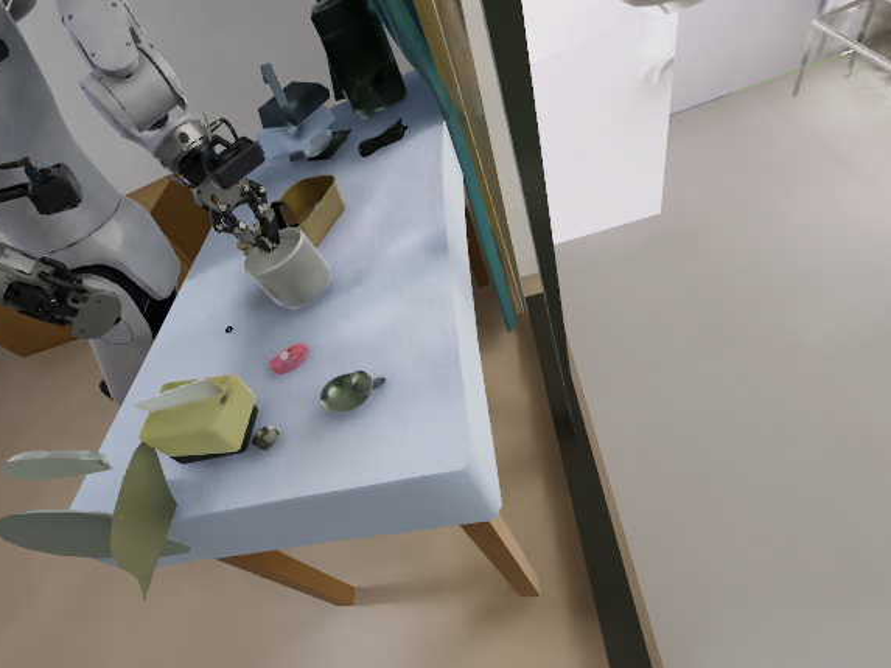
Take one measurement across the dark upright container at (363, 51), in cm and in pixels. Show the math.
Actual span ~ 13.8 cm
Opposite edges: (332, 65), (388, 40)
Span in the image = sqrt((388 - 332)**2 + (65 - 40)**2) = 61 px
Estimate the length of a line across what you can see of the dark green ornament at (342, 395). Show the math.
Actual span ~ 6.7 cm
Opposite edges: (327, 410), (367, 373)
Span in the image = sqrt((367 - 327)**2 + (410 - 373)**2) = 54 px
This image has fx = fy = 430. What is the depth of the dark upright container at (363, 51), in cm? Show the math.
Depth = focal length * actual span / span in the image = 430 * 13.8 / 61 = 97.3 cm
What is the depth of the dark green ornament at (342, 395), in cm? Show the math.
Depth = focal length * actual span / span in the image = 430 * 6.7 / 54 = 53.4 cm
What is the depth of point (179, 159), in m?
0.574
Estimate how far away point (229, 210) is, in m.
0.611
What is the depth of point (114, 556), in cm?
45.9
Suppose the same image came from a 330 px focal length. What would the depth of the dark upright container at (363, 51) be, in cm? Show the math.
Depth = focal length * actual span / span in the image = 330 * 13.8 / 61 = 74.7 cm
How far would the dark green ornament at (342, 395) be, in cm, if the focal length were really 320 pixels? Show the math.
Depth = focal length * actual span / span in the image = 320 * 6.7 / 54 = 39.7 cm
